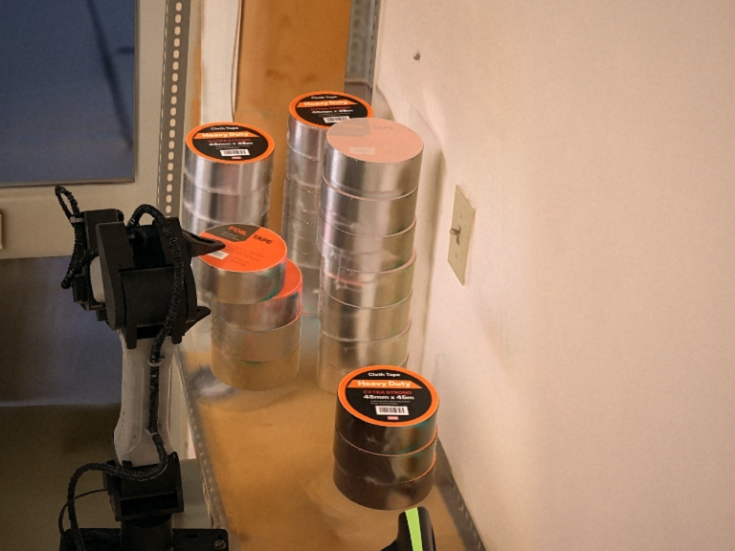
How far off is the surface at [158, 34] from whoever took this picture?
2.73 metres.
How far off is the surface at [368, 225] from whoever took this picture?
2.17 metres.
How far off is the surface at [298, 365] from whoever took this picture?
2.36 metres.
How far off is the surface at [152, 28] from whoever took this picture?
2.72 metres.
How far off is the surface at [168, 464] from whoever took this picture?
1.94 metres.
